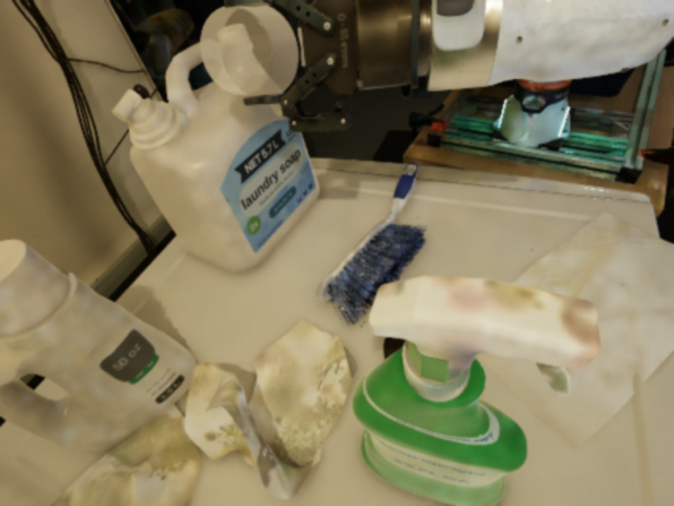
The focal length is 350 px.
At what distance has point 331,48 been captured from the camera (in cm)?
30.0

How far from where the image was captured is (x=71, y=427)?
1.126ft

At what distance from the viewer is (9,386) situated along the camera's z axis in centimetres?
29.1

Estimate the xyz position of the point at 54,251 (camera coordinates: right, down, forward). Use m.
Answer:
(-0.436, -0.003, 0.540)

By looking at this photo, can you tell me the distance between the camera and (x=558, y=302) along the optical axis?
11.7cm

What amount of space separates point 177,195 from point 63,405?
0.250 metres

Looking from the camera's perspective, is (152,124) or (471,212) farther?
(471,212)

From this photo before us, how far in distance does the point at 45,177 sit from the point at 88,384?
1.194 feet

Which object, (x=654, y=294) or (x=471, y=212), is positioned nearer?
(x=654, y=294)

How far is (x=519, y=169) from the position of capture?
35.94 inches

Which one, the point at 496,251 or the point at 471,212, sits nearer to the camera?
the point at 496,251

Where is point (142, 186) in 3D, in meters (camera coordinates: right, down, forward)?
(-0.364, -0.125, 0.655)

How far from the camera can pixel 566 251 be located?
1.448ft

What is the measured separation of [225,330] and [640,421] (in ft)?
1.443

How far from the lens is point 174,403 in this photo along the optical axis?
397 mm

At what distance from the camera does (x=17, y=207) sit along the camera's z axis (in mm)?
488

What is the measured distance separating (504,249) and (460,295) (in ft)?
1.256
